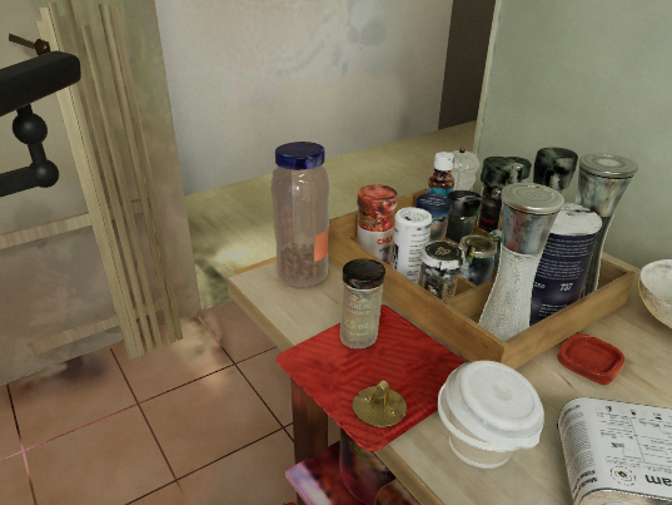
1. what is distance of the small red lid at pixel x=605, y=360 to the camera
(A) 654 mm
(B) 1229 mm
(A) 654 mm
2. Tell me how far into the scene the coffee tin at pixel x=648, y=460 sits, measured from the camera.
(A) 464 mm
(B) 222 mm
(C) 51 mm
(D) 106 mm
(A) 464 mm
3. Report the depth value at the large jar at pixel x=303, y=217.
(A) 234 mm
(B) 1277 mm
(C) 726 mm
(D) 412 mm
(C) 726 mm
4. the depth at the spot at x=108, y=75?
(A) 817 mm
(B) 1649 mm
(B) 1649 mm
5. What's the camera's distance to the red mat at pixel x=339, y=366?
(A) 641 mm
(B) 1042 mm
(C) 1693 mm
(D) 395 mm
(A) 641 mm
6. What is the depth value of the salt grinder at pixel x=513, y=307?
(A) 639 mm
(B) 341 mm
(A) 639 mm
